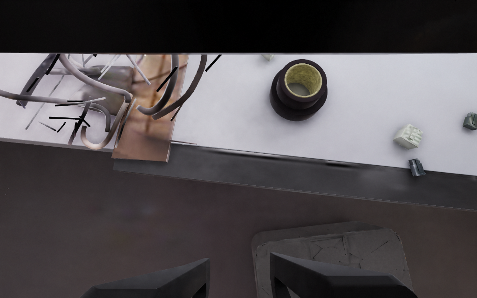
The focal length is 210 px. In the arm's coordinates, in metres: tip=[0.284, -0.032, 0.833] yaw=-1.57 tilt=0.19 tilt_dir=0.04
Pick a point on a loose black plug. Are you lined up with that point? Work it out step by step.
Loose black plug: pixel (414, 165)
Going straight down, the gripper lands at: (240, 201)
Offset right in the picture ≈ 0.187 m
Offset up in the picture ≈ 0.071 m
Picture right, in the arm's axes = (cos(yaw), sin(yaw)) = (cos(-1.57), sin(-1.57)) = (0.001, -1.000)
Picture up, in the arm's axes = (-sin(yaw), cos(yaw)) = (1.000, 0.001)
Move = offset right * picture right + offset up * picture up = 0.187 * (0.001, -1.000) + 0.071 * (1.000, 0.001) = (0.071, -0.187) m
New position = tip + move = (0.284, -0.032) + (0.071, -0.187) = (0.355, -0.219) m
Distance to move = sqrt(0.071^2 + (-0.187)^2) = 0.200 m
Lined up (within 0.02 m)? 0.200 >= 0.02, so no
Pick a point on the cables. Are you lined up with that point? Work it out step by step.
Cables: pixel (42, 69)
Going straight down, the gripper lands at: (240, 201)
Offset right in the picture ≈ -0.230 m
Offset up in the picture ≈ 0.182 m
Picture right, in the arm's axes = (cos(yaw), sin(yaw)) = (cos(-1.57), sin(-1.57)) = (0.001, -1.000)
Picture up, in the arm's axes = (-sin(yaw), cos(yaw)) = (1.000, 0.001)
Move = offset right * picture right + offset up * picture up = -0.230 * (0.001, -1.000) + 0.182 * (1.000, 0.001) = (0.182, 0.230) m
New position = tip + move = (0.284, -0.032) + (0.182, 0.230) = (0.466, 0.198) m
Distance to move = sqrt(0.182^2 + 0.230^2) = 0.293 m
Lined up (within 0.02 m)? 0.293 >= 0.02, so no
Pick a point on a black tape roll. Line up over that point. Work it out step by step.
Black tape roll: pixel (316, 76)
Going straight down, the gripper lands at: (240, 201)
Offset right in the picture ≈ 0.079 m
Offset up in the picture ≈ 0.160 m
Picture right, in the arm's axes = (cos(yaw), sin(yaw)) = (cos(-1.57), sin(-1.57)) = (0.001, -1.000)
Picture up, in the arm's axes = (-sin(yaw), cos(yaw)) = (1.000, 0.001)
Move = offset right * picture right + offset up * picture up = 0.079 * (0.001, -1.000) + 0.160 * (1.000, 0.001) = (0.160, -0.079) m
New position = tip + move = (0.284, -0.032) + (0.160, -0.079) = (0.444, -0.111) m
Distance to move = sqrt(0.160^2 + (-0.079)^2) = 0.178 m
Lined up before moving (within 0.02 m)? 0.178 >= 0.02, so no
